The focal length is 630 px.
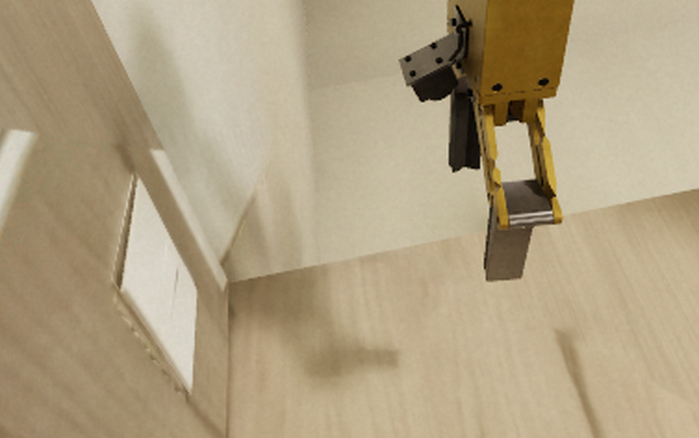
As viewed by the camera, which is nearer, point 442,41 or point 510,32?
point 510,32

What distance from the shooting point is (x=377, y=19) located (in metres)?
2.195

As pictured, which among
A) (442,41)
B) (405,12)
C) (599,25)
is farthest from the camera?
(405,12)

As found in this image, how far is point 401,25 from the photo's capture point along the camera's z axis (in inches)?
84.65

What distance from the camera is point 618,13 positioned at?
2.005 meters

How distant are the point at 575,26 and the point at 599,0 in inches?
6.08

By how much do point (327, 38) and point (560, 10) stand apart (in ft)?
6.397

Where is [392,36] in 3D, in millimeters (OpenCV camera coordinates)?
(146, -614, 2117)

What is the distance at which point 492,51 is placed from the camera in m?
0.315

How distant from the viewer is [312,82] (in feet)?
6.637

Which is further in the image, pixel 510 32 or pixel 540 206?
pixel 540 206

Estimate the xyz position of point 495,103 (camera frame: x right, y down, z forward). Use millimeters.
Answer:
(76, -61, 338)

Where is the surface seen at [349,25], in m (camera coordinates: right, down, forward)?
(0.004, -0.683, 2.201)

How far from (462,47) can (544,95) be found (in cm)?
4.8

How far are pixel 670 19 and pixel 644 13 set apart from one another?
72mm

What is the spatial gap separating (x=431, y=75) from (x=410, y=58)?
22mm

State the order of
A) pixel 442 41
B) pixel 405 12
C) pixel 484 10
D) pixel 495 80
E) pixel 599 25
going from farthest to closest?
pixel 405 12 → pixel 599 25 → pixel 442 41 → pixel 495 80 → pixel 484 10

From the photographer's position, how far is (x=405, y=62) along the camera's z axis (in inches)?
14.62

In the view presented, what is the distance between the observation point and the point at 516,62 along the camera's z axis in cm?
32.1

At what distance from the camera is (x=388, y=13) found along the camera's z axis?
220.6 cm

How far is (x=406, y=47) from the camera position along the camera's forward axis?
81.28 inches

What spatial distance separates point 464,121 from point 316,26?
6.182 feet
